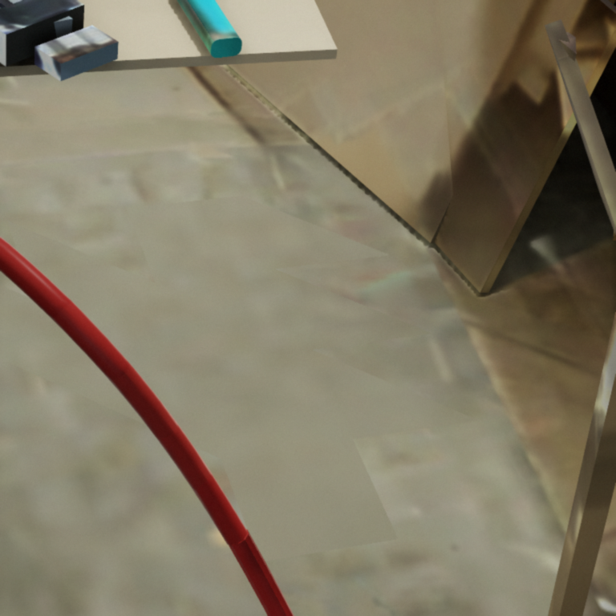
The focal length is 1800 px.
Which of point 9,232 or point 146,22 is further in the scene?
point 9,232

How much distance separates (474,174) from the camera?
7.070 ft

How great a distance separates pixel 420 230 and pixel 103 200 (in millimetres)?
397

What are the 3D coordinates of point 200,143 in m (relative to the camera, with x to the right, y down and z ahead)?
(-0.140, -0.214, 2.348)

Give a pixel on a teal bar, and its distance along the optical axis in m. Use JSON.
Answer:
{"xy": [228, 45], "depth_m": 0.925}

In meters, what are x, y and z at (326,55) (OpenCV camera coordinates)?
(0.010, -0.133, 0.946)

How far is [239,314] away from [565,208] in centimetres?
48.6

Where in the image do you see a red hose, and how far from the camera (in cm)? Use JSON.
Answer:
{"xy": [65, 309], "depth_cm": 77.6}

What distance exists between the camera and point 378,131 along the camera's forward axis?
7.470 feet

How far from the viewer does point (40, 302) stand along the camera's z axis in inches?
30.61

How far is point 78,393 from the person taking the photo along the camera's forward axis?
1964 mm

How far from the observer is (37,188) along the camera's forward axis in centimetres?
223.9

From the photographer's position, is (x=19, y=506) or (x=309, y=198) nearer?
(x=19, y=506)

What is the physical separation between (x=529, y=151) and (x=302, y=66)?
1.384 ft

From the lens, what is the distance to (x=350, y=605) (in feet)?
5.805

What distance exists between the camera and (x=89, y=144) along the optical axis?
232.2 centimetres

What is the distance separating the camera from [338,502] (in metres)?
1.875

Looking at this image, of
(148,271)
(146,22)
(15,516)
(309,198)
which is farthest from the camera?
(309,198)

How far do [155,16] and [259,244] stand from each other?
1.248 meters
